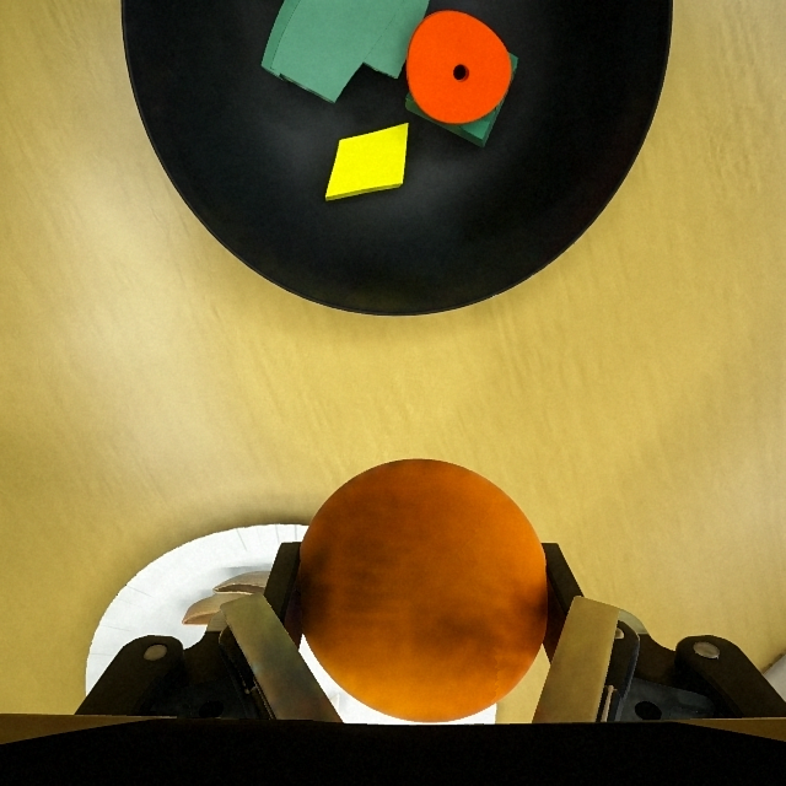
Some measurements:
Question: Please report the distance between the fingertips and the red disc. A rough figure will do.
Answer: 6 in

Question: Please report the distance between the fingertips and the yellow block at (365,152). A rough figure will do.
Answer: 6 in

